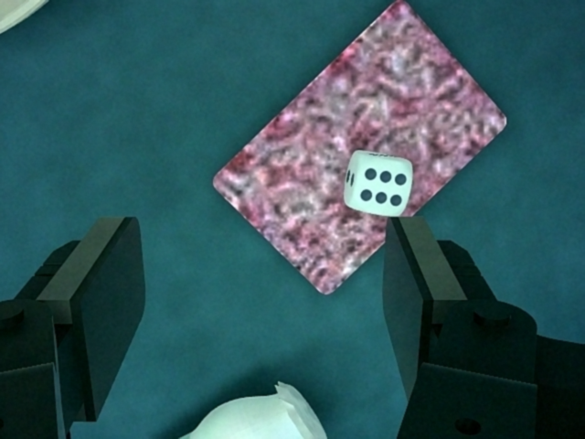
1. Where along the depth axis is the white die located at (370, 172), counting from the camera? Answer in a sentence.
Judging by eye, the white die located at (370, 172) is 201 millimetres from the camera.
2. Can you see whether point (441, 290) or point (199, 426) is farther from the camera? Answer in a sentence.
Between point (441, 290) and point (199, 426), the more distant from the lens is point (199, 426).
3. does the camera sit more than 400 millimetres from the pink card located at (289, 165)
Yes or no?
no
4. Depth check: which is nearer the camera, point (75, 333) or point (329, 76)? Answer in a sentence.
The nearer to the camera, of point (75, 333) and point (329, 76), is point (75, 333).
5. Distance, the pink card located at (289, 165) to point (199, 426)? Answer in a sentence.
The estimated distance from point (199, 426) to the pink card located at (289, 165) is 89 millimetres.
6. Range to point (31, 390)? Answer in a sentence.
The picture puts point (31, 390) at a depth of 68 millimetres.
